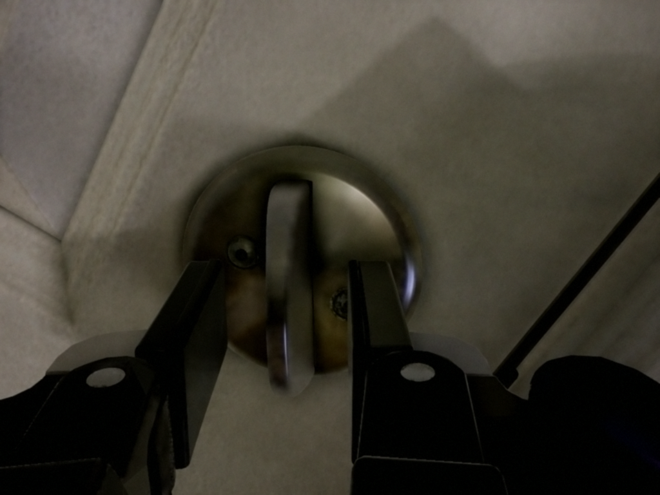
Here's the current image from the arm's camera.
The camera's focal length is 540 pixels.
<question>Need to know if the spot at [567, 14] is further from the camera than the spot at [130, 35]. True or false?</question>
<answer>false</answer>
<question>How far is it from the spot at [130, 35] over to the spot at [513, 411] (inches)? Spell it out.</question>
<answer>five inches</answer>
<question>What's the depth of the spot at [433, 109] in this frame (inches)? Spell it out.</question>
<answer>five inches</answer>
<question>Report the depth value at the spot at [586, 291]. Give it in inches. Spell it out.</question>
<answer>five inches</answer>
<question>Say whether the spot at [153, 172] is located less than 10 inches from the camera that shot this. True or false?</question>
<answer>true</answer>
